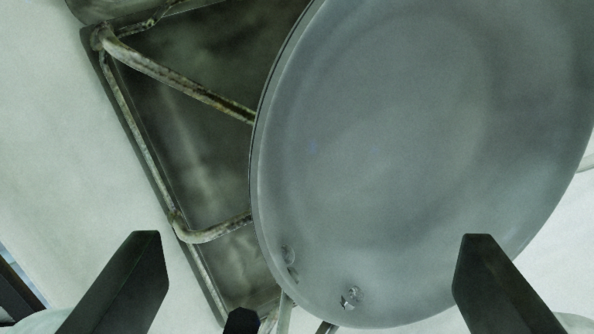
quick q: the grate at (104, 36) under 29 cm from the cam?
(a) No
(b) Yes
(b)
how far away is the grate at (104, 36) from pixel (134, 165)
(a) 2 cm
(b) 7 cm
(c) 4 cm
(b)
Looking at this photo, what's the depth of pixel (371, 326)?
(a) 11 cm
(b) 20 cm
(b)
